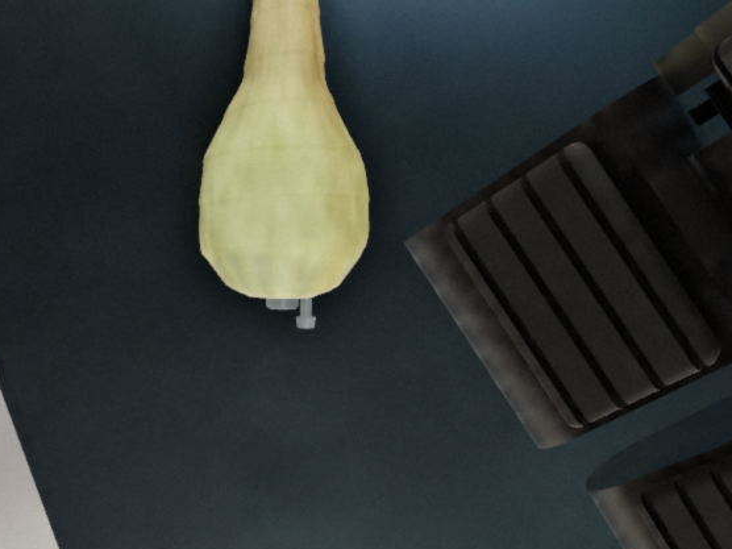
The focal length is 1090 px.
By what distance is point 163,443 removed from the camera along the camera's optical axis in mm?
175

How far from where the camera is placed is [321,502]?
0.597 ft

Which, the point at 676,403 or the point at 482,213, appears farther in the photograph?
the point at 676,403

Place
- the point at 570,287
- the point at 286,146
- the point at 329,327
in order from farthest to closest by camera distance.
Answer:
the point at 329,327 → the point at 286,146 → the point at 570,287

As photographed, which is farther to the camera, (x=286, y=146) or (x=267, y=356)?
(x=267, y=356)

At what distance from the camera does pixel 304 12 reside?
0.487ft

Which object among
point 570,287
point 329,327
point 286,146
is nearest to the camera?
point 570,287

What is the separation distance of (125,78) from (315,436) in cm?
6.5

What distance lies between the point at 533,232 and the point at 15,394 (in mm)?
108

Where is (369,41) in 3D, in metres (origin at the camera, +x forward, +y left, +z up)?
(0.161, 0.000, 0.034)

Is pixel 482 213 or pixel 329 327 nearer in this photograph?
pixel 482 213

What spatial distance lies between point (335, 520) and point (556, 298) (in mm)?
103

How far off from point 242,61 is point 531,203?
0.080 metres

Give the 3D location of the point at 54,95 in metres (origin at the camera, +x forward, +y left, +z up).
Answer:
(0.157, 0.046, 0.026)

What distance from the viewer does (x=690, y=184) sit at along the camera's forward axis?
0.090 metres

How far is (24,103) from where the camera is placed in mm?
157

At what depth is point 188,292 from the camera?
168mm

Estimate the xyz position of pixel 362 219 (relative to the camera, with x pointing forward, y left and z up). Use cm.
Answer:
(15.0, 0.1, 0.8)

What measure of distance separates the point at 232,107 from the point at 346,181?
19 millimetres

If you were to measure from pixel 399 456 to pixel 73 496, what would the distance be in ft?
0.178

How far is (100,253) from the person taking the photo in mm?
165

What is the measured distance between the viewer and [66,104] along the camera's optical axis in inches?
6.21

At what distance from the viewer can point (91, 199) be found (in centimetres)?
16.2
